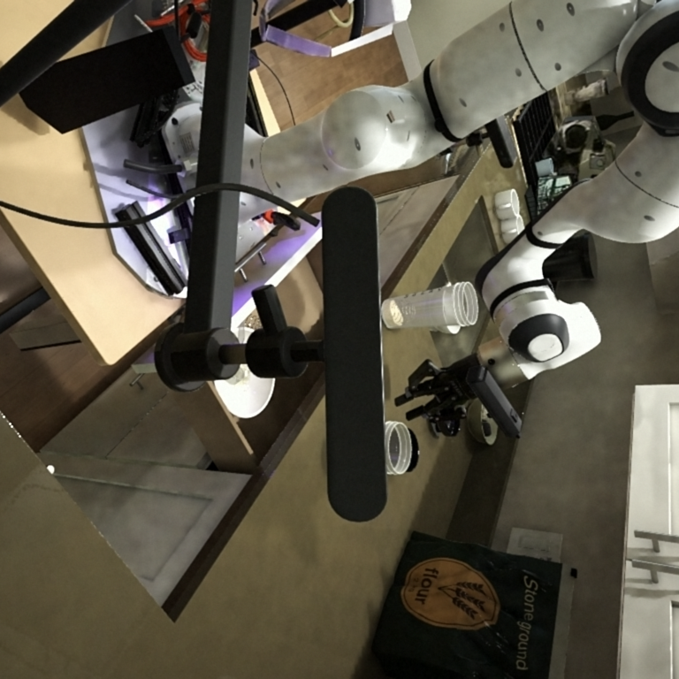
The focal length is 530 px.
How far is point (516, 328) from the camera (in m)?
0.814
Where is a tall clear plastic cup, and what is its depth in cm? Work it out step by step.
Position in the image: (445, 308)
Endpoints: (426, 291), (432, 327)
Size in pixels = sqrt((432 - 426)**2 + (327 - 291)**2) = 36 px
Real size ~ 7.8 cm
Distance from the camera = focal length * real size / size in pixels = 530 * 7.8 / 36 = 114.8 cm
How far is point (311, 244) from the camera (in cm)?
110.2
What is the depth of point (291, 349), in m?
0.298
